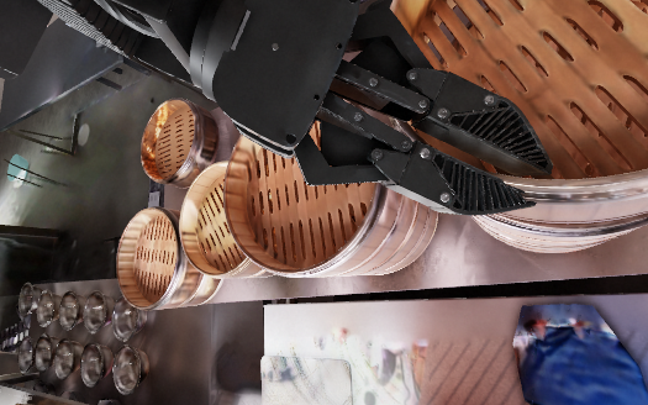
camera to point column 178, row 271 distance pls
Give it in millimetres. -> about 631 millimeters
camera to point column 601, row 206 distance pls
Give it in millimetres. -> about 178 millimeters
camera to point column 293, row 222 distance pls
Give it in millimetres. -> about 412 millimeters
